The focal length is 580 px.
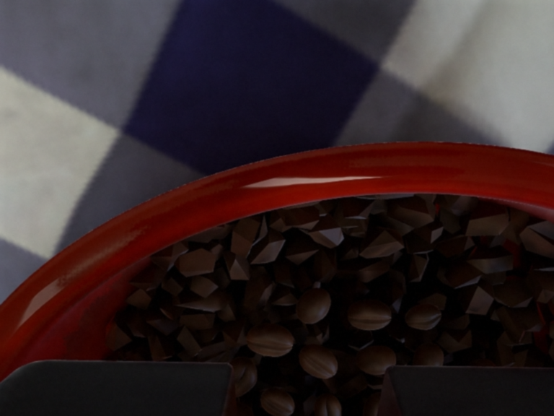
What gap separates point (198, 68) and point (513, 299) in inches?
3.39

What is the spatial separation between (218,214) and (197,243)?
0.157 feet

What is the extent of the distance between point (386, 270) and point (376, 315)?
0.036 feet

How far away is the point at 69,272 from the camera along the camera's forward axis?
0.267 feet

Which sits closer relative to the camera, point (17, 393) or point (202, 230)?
point (17, 393)

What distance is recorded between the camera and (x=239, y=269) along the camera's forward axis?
5.03 inches

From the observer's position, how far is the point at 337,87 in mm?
127

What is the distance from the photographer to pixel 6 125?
0.433ft

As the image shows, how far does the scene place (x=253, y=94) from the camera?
12.8cm

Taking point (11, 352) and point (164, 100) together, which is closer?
point (11, 352)

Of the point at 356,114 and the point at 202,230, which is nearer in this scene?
the point at 202,230

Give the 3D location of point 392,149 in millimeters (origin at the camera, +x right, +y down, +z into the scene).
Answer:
(15, -7, 74)

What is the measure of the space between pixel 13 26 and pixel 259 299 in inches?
3.11

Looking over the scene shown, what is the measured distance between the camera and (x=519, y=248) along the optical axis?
13.0 centimetres

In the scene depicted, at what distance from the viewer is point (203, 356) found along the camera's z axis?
0.139m

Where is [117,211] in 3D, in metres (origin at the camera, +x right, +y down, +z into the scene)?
(-0.038, 0.001, 0.140)

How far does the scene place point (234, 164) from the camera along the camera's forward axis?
0.442 ft
